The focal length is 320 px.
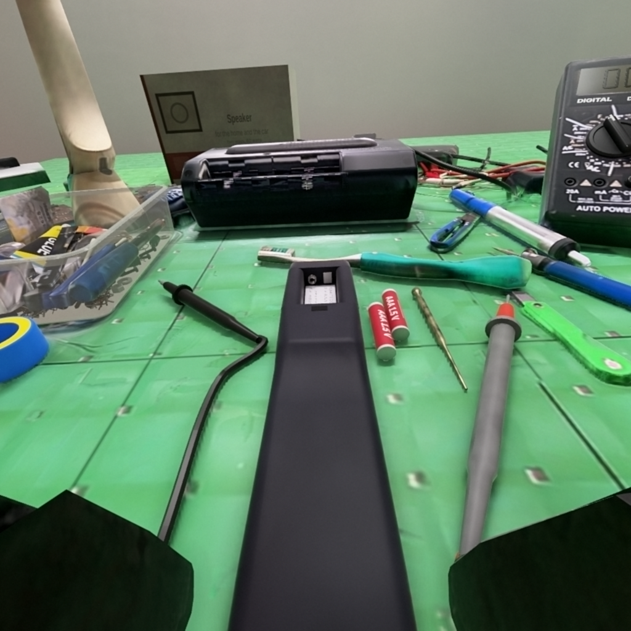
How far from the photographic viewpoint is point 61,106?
299 millimetres

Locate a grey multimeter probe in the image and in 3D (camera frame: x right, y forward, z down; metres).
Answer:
(482,476), at (0.056, 0.109, 0.054)

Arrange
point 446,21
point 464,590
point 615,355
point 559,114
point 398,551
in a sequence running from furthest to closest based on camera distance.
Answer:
point 446,21, point 559,114, point 615,355, point 398,551, point 464,590

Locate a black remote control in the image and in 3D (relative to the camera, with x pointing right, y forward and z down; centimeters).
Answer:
(327,460), at (0.4, 11.1, 5.0)

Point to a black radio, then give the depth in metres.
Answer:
(303, 183), 0.311 metres

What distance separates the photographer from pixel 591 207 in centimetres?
25.7

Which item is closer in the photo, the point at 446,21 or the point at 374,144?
the point at 374,144

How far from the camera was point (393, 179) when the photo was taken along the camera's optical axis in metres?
0.306

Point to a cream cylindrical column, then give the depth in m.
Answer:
[60, 61], 0.285 m

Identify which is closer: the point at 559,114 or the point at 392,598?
the point at 392,598

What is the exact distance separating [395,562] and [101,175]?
0.408 meters

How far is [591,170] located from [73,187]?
0.484 m

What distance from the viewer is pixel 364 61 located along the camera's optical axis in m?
0.827

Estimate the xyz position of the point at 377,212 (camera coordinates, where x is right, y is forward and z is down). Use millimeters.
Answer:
(65, 336, -107)

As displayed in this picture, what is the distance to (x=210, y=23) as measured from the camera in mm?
795

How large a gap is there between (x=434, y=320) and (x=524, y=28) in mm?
1015

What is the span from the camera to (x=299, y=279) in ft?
0.682

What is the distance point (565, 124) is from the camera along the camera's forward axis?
29.1 centimetres

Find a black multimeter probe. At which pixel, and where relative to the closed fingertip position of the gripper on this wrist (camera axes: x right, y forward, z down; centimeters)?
(191, 300), offset (-8.2, 13.7, -6.5)

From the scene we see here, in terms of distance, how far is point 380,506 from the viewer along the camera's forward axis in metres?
0.097

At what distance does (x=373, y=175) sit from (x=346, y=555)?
0.298 m

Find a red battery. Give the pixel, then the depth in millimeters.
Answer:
(382,351), 166 millimeters

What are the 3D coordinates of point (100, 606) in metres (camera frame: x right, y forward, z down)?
(-0.029, 0.044, 0.040)
